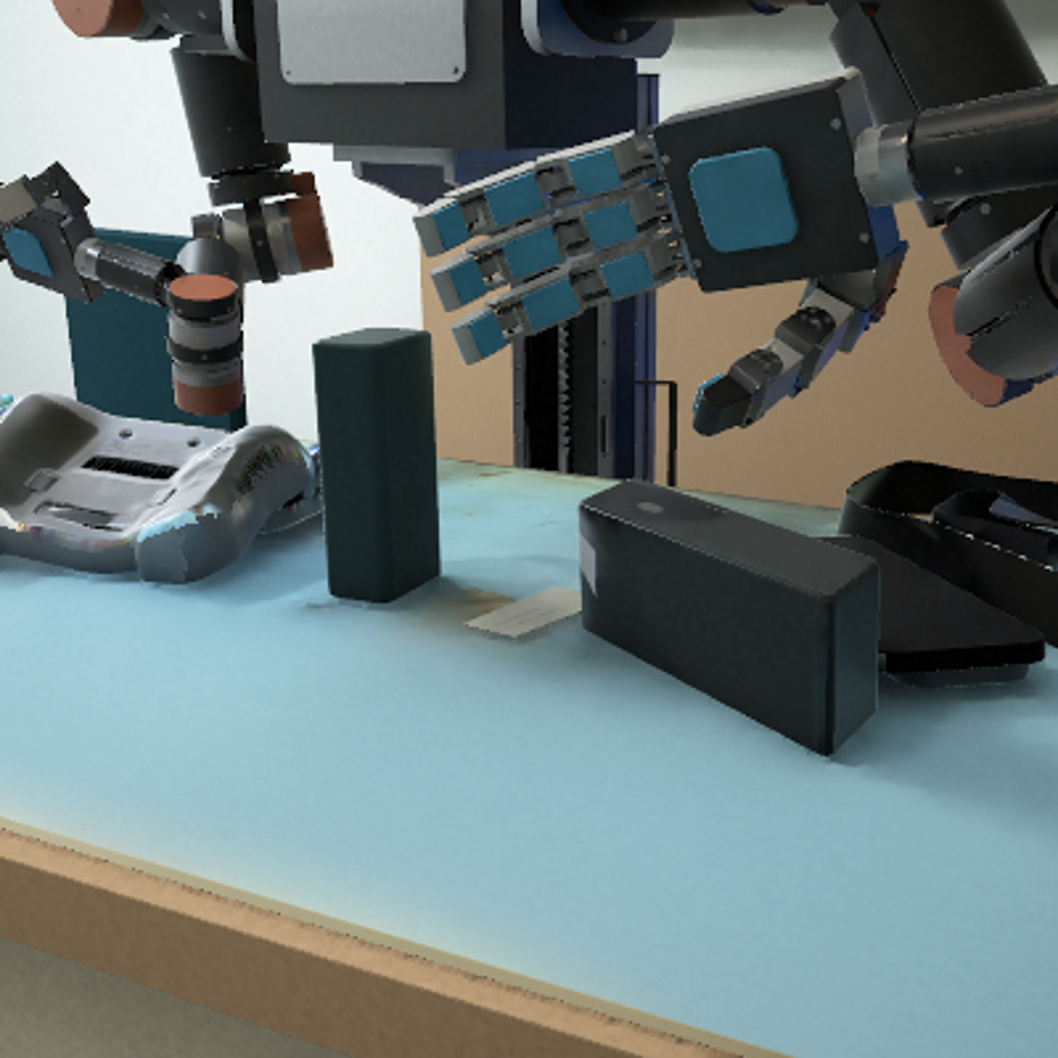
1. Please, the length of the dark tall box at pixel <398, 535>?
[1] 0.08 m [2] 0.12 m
2
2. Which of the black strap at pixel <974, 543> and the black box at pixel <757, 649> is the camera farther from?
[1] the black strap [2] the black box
1
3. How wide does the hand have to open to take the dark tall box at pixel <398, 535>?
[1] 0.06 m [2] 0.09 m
1
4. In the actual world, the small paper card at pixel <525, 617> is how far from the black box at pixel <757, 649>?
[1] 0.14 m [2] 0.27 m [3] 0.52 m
1
